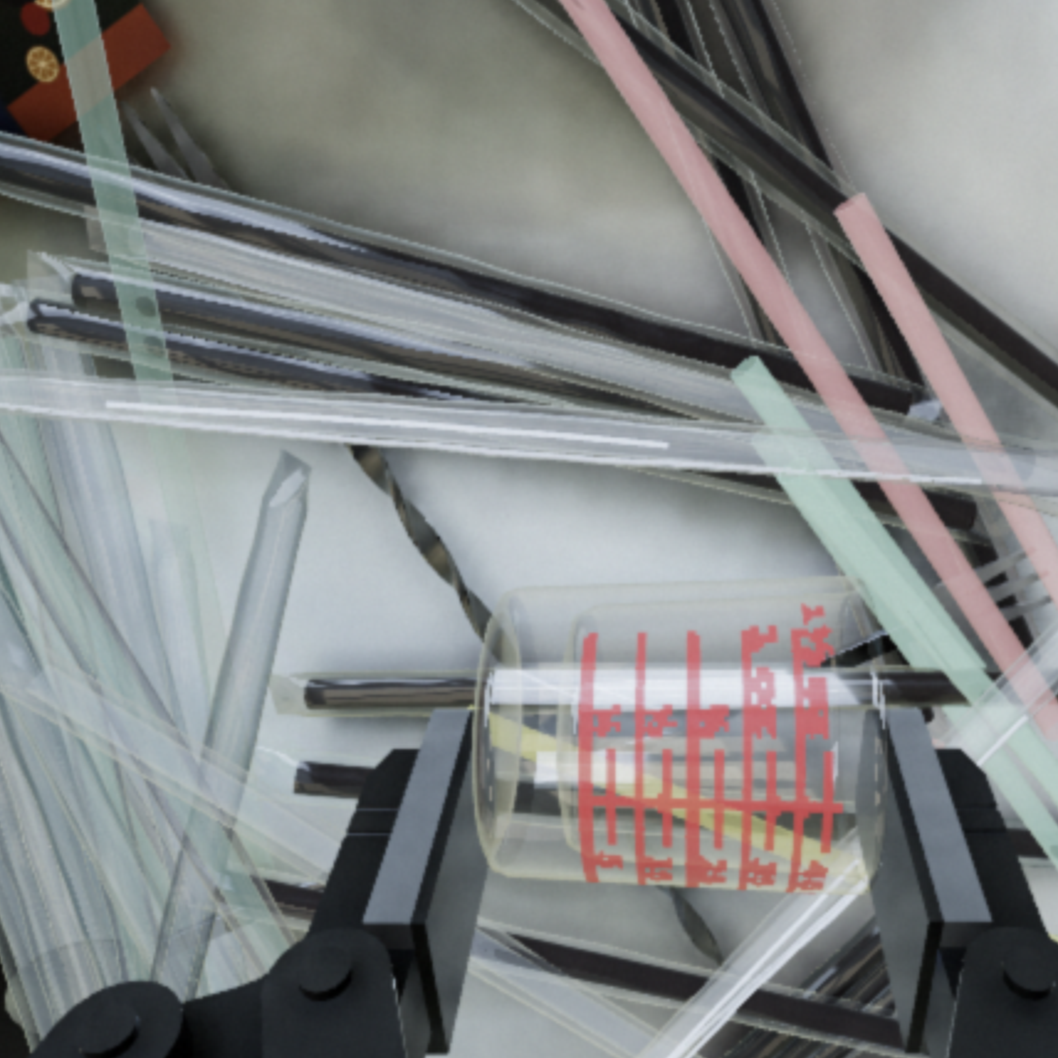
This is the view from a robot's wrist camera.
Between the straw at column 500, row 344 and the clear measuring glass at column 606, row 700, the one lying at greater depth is the straw.
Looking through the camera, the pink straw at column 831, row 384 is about 17.4cm away.
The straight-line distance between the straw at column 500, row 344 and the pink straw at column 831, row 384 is 5.8cm.
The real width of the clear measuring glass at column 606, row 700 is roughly 5.2cm.
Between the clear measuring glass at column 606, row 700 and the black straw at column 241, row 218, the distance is 11.0cm.
